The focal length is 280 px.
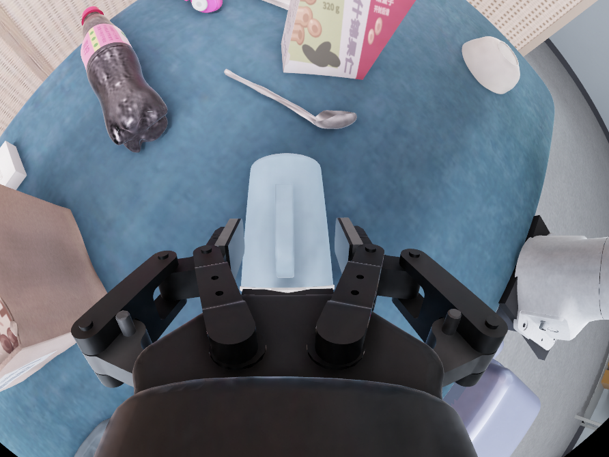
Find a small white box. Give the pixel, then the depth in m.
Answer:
(5, 167), 0.192 m

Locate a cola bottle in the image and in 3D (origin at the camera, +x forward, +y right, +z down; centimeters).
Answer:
(125, 88), at (20.1, -16.9, -13.1)

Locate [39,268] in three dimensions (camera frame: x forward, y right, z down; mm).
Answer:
(148, -210, 36)

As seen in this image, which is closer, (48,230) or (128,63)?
(48,230)

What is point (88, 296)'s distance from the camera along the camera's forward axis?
0.655 feet

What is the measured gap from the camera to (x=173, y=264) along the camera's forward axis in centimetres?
10.5

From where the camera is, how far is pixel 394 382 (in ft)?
0.184

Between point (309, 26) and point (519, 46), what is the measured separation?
106.3 centimetres

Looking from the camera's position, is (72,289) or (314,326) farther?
(72,289)

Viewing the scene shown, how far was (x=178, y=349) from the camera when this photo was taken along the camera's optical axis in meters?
0.064

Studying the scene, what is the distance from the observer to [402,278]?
0.110 meters

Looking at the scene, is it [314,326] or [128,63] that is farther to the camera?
[128,63]

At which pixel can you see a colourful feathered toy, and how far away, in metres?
[201, 1], 0.260 metres

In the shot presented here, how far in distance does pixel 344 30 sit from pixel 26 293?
354mm

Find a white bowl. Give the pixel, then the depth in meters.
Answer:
(502,76), 0.330 meters

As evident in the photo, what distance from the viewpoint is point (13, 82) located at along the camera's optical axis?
17.83 inches

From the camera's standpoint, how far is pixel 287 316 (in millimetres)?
79

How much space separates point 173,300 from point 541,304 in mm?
432

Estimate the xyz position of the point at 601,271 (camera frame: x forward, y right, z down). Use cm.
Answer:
(19.3, 35.8, 5.8)

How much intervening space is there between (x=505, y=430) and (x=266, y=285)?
468 millimetres

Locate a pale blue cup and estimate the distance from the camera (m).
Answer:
(291,259), 0.178 m

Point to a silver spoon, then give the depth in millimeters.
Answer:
(332, 118), 271 millimeters

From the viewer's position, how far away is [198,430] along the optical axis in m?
0.023
